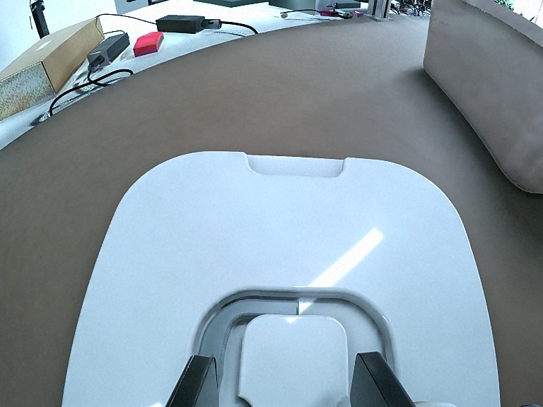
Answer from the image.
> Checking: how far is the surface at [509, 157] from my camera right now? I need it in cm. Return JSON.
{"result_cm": 18.6}
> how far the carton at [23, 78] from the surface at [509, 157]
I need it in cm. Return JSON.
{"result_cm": 64.0}
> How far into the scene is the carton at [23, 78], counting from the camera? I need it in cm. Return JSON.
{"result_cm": 27.2}
